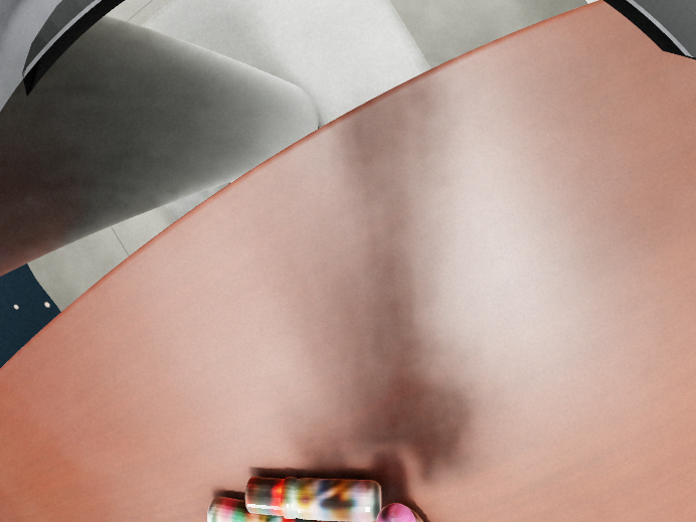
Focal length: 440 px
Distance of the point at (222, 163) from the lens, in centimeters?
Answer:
About 31.9 cm
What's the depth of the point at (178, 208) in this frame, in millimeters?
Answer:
About 694 mm
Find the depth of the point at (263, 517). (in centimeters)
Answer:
About 20.8 cm
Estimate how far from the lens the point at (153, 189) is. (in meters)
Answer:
About 0.231 m
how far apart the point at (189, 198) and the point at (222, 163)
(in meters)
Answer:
About 0.405 m
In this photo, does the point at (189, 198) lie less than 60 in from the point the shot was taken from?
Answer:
Yes
